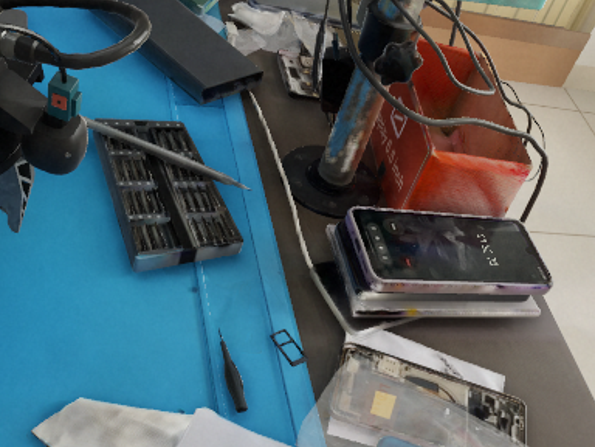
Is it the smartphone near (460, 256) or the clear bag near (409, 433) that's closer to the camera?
clear bag
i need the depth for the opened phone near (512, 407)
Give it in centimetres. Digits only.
58.1
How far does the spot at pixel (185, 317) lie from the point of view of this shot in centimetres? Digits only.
57.1
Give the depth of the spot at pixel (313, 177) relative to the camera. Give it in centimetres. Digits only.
71.4
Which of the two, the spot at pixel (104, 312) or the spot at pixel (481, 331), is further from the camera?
spot at pixel (481, 331)
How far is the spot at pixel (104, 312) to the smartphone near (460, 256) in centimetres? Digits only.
27.5
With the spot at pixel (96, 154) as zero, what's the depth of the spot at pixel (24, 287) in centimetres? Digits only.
-11.9
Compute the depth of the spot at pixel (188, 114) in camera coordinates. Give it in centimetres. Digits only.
74.7
